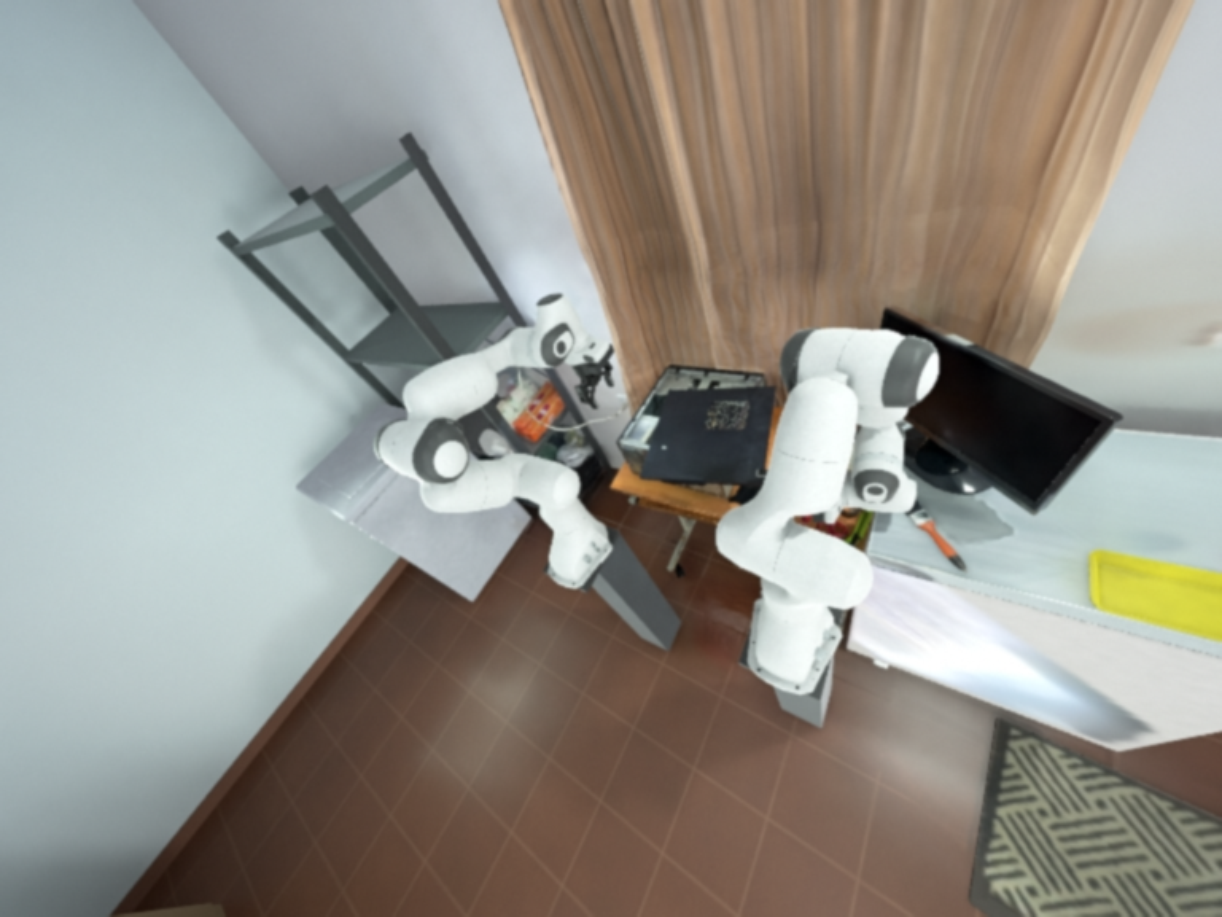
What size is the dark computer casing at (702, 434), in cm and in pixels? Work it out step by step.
True span: about 36.1 cm
Opposite edges: (654, 433), (770, 436)
Apparent span = sqrt((770 - 654)^2 + (436 - 433)^2) = 116 px
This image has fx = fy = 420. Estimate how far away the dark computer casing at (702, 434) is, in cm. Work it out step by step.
Depth = focal length * true span / apparent span = 420 * 36.1 / 116 = 130.7 cm
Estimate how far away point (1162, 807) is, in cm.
115.0
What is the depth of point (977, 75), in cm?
67.9
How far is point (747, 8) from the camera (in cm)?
74.7
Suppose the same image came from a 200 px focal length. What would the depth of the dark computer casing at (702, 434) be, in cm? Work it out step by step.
Depth = focal length * true span / apparent span = 200 * 36.1 / 116 = 62.2 cm
